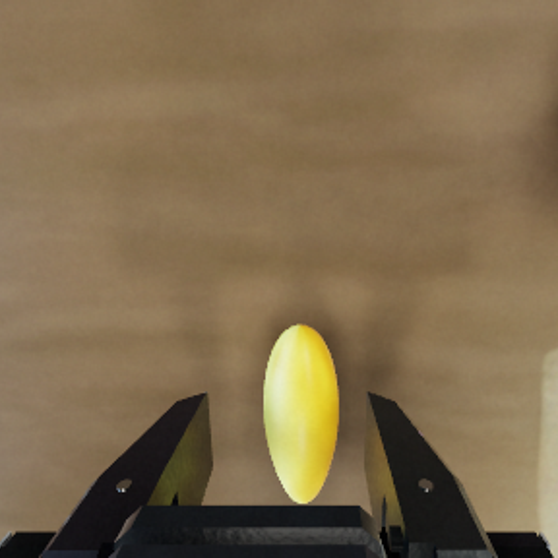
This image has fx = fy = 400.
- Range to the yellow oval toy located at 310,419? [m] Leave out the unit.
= 0.108
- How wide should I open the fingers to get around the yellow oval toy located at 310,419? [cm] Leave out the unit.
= 2.1
